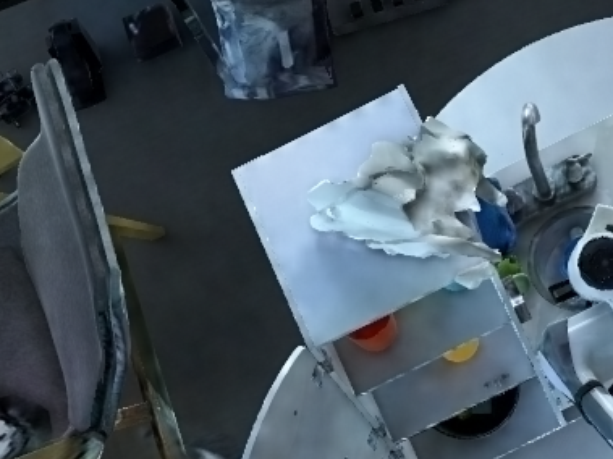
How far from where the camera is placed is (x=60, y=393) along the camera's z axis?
11.746 ft

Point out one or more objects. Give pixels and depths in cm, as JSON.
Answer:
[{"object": "cloth", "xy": [435, 173], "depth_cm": 218.6}, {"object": "lounge chair", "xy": [38, 348], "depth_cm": 361.8}]

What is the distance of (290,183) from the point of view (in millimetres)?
2279

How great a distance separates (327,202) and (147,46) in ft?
6.92

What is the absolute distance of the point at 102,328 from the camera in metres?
3.03

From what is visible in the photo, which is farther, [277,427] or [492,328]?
[492,328]

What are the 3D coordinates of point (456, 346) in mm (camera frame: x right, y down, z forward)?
(206, 161, 2371)

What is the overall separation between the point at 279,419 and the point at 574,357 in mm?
383

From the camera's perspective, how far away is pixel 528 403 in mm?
2866

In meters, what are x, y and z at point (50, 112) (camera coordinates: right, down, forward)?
(-0.457, -0.210, 3.114)

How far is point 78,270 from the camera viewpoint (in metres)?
3.32

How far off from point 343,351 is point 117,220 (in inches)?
64.47

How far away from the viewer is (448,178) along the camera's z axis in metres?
2.18

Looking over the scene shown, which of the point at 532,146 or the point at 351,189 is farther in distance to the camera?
the point at 532,146

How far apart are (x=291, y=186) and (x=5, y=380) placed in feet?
4.82

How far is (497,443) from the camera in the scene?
285.4 centimetres

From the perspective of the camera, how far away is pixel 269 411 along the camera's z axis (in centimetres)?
211.9

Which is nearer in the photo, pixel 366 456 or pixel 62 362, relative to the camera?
pixel 366 456
